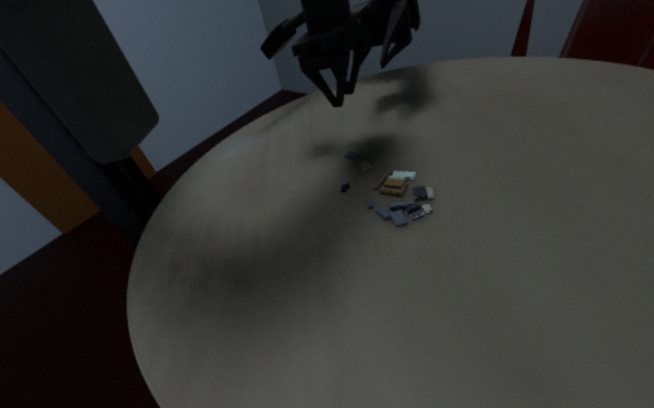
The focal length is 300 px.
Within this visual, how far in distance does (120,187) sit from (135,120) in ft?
0.574

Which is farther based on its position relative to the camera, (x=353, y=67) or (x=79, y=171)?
(x=79, y=171)

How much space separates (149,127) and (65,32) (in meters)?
0.197

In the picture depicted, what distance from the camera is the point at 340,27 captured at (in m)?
0.403

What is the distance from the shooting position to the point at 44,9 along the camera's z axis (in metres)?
0.394

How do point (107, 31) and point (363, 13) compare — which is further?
point (107, 31)

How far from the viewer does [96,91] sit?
463 millimetres

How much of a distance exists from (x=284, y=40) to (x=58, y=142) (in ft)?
1.661

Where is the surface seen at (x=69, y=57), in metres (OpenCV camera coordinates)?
(-0.413, -0.239, 0.422)

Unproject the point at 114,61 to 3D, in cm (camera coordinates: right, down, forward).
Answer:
(-40.3, -27.2, 51.4)

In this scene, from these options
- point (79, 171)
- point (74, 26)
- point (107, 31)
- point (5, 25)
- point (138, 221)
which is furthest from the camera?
point (138, 221)

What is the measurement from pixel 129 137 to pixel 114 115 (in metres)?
0.046

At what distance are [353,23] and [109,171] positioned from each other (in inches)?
21.93

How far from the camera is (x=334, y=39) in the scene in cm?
39.3

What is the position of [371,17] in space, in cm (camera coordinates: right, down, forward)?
(5.6, -30.7, 56.6)

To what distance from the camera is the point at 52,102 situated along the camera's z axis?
0.439m

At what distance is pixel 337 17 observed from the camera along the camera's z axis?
40.9cm

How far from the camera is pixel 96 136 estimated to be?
0.480 metres

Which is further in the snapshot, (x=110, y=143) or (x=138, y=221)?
(x=138, y=221)

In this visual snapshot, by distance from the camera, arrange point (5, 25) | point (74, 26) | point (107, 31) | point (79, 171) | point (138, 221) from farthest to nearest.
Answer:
point (138, 221) > point (79, 171) > point (107, 31) > point (74, 26) > point (5, 25)

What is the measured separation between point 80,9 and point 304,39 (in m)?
0.395

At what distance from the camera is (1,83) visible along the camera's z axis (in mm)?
450

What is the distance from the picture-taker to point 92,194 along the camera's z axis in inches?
24.37
